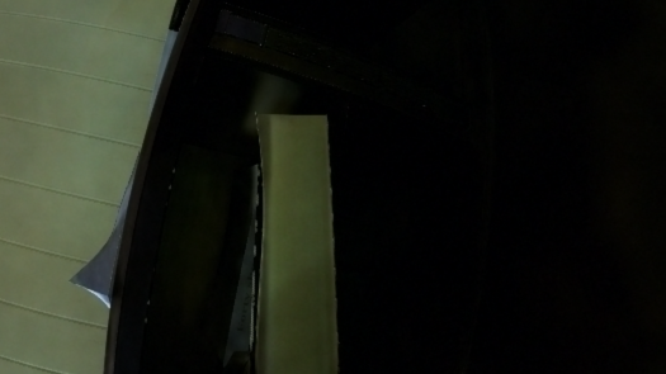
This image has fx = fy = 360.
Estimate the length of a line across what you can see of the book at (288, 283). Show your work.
True size ~ 3.0 cm
Edge pixels: (252, 285), (336, 281)
Apparent size = sqrt((336 - 252)**2 + (285 - 281)**2) = 84 px
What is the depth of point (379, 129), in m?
0.288
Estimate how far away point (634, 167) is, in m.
0.145
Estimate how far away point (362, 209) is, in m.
0.446
